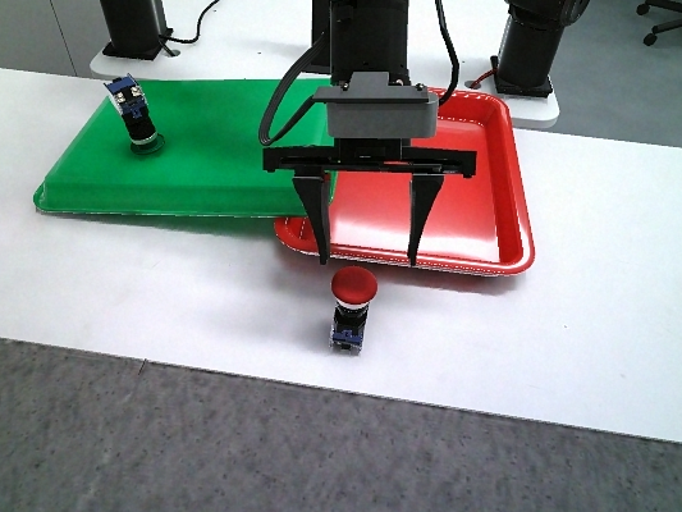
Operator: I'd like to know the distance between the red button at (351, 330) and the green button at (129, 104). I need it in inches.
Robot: Somewhere around 12 in.
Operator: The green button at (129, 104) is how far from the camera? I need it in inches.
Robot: About 20 in.
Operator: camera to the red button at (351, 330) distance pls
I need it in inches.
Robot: About 17 in from the camera.
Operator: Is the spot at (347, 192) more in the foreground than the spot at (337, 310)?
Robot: No.
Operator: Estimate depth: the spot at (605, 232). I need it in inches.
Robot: I'd estimate 23 in.
